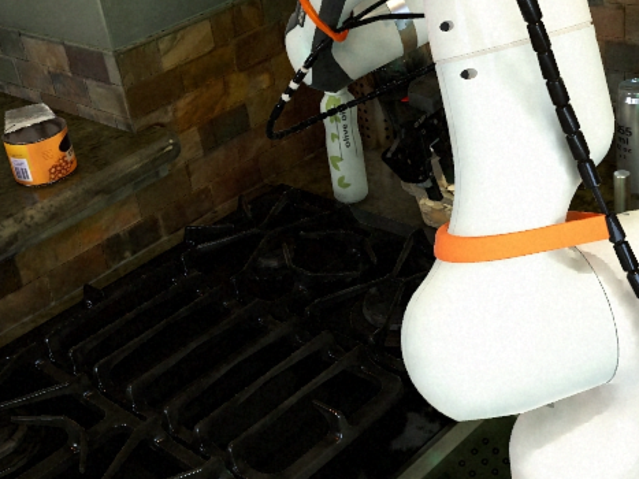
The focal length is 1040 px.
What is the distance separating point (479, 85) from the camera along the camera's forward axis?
0.674 meters

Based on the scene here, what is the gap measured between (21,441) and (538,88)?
0.739 metres

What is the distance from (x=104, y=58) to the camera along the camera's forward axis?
1.409 m

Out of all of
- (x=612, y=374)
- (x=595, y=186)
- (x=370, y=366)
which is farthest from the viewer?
(x=370, y=366)

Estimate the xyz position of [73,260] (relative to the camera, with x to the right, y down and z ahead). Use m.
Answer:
(-0.337, 0.029, 1.417)

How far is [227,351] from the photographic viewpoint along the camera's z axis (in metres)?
1.253

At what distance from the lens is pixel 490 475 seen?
1050 millimetres

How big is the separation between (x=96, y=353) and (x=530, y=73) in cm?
78.8

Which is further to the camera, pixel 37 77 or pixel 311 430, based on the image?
pixel 37 77

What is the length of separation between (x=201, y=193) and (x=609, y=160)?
61.0 centimetres

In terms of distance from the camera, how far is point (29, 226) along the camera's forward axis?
1.274m

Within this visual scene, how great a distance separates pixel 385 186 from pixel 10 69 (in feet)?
2.029

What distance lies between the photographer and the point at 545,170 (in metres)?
0.669

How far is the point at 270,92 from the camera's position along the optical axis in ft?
5.269

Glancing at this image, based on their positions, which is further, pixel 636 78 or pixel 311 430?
pixel 636 78

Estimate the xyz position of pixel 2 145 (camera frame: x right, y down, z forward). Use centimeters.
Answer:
(-45.4, -13.4, 147.5)

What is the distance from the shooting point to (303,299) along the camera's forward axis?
4.224 ft
